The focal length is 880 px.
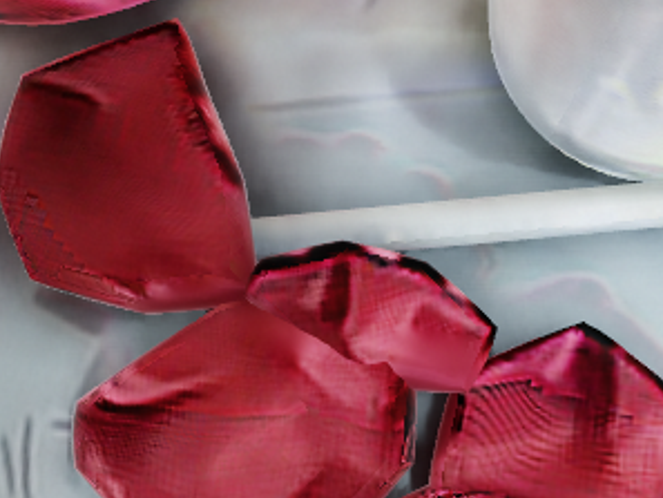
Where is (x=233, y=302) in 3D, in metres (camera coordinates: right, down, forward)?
(-0.016, 0.009, 0.140)

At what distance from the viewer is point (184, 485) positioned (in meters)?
0.124

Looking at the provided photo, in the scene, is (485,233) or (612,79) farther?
(485,233)

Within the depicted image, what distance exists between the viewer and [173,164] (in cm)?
14.0

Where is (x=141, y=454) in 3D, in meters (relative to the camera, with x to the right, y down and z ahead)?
(-0.028, 0.030, 0.127)

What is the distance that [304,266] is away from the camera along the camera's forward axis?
133 mm

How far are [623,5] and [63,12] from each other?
98mm

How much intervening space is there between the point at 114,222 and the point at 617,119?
0.078 m

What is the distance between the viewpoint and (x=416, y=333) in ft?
0.427

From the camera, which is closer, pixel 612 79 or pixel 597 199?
pixel 612 79

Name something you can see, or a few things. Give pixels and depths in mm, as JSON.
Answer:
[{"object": "long white rod", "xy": [581, 204], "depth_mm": 142}]

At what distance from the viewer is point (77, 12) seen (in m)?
0.158

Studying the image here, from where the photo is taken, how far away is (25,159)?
5.76 inches

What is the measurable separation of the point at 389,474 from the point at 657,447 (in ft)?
0.139

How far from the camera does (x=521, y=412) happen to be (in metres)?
0.137

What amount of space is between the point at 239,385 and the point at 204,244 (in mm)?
23

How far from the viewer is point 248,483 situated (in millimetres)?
126
